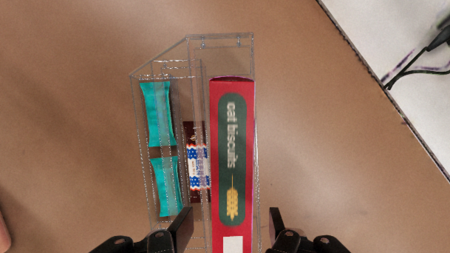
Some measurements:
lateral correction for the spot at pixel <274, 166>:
Right: 3 in.
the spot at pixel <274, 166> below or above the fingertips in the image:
Above.
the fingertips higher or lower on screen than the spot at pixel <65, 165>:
Lower.
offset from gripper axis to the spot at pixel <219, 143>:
Left: 0 in and up: 2 in.
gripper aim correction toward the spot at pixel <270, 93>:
Right: 2 in and up: 5 in.
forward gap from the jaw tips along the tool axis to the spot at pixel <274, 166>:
10 in.
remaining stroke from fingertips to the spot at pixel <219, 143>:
1 in.
